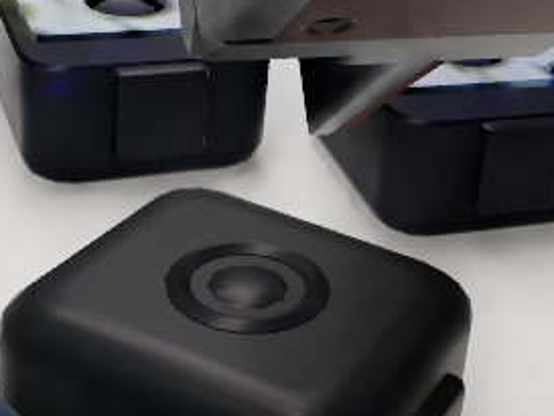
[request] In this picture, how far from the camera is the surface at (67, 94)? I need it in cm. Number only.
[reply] 22.2
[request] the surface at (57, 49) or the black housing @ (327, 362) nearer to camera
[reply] black housing @ (327, 362)
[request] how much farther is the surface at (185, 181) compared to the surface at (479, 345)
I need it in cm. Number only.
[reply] 3.9
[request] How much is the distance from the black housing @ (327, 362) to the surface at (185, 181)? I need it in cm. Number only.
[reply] 9.3
